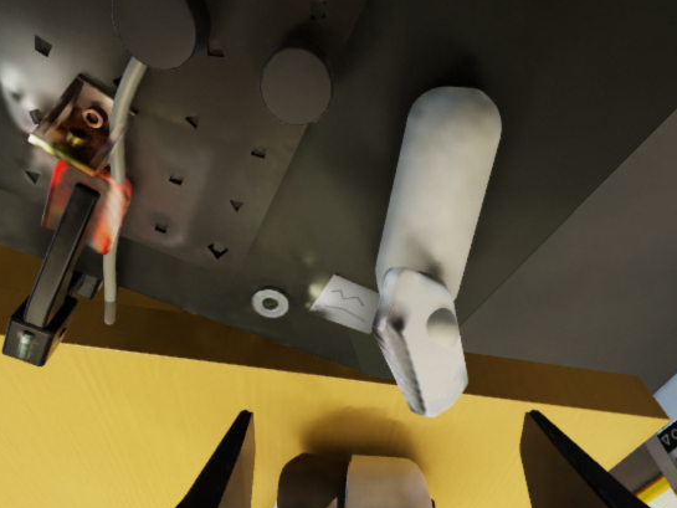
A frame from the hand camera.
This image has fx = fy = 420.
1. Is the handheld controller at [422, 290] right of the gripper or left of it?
right
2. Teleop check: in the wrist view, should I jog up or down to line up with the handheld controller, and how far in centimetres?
up 1.7cm
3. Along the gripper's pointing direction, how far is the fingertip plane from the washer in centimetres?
approx. 11.9cm
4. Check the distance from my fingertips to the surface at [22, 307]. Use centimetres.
approx. 16.6cm
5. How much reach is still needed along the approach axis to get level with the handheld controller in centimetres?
approx. 6.0cm
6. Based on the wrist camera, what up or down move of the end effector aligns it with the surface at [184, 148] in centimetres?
up 6.6cm
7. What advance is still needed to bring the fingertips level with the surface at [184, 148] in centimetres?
approx. 8.3cm
